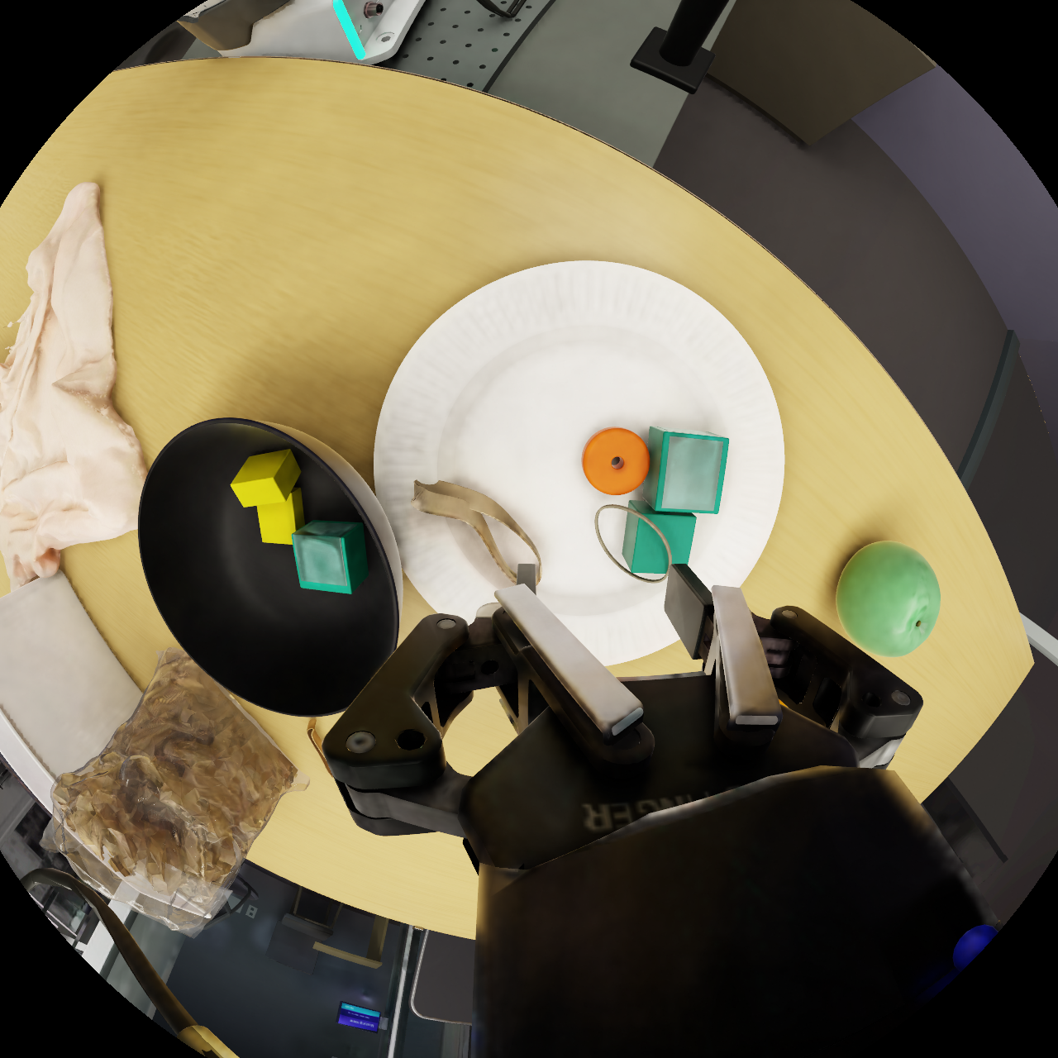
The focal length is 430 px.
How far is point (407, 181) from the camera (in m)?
0.174
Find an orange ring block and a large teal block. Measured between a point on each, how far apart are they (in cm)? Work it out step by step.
Orange ring block: at (602, 453), depth ≈ 21.4 cm
Large teal block: at (669, 478), depth ≈ 20.2 cm
Gap in the image plane ≈ 3.5 cm
Depth gap = 21.4 - 20.2 = 1.2 cm
Distance = √(gap in the image plane² + depth gap²) = √(3.5² + 1.2²) = 3.7 cm
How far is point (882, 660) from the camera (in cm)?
28.5
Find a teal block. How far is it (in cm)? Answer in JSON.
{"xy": [321, 554], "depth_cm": 21.1}
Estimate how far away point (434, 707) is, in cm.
9.8
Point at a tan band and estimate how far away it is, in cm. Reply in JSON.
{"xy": [460, 500], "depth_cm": 22.1}
